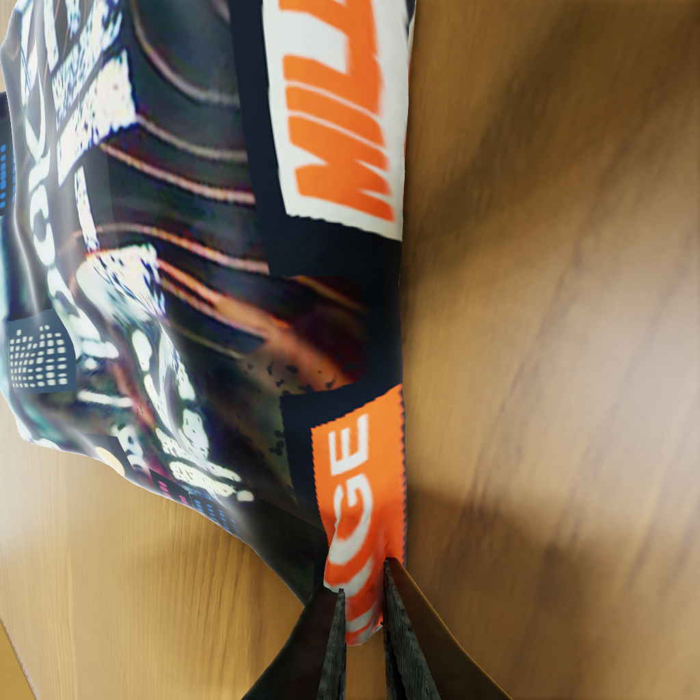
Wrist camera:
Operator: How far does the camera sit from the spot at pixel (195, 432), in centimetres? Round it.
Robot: roughly 8 centimetres
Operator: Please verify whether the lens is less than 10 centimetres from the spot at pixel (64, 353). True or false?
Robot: false
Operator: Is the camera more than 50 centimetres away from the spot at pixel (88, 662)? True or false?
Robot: false
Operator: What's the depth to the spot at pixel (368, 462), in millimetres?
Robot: roughly 69 millimetres
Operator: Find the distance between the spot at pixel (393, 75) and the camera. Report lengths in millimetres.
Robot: roughly 59 millimetres
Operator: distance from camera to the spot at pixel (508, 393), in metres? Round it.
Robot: roughly 0.07 metres
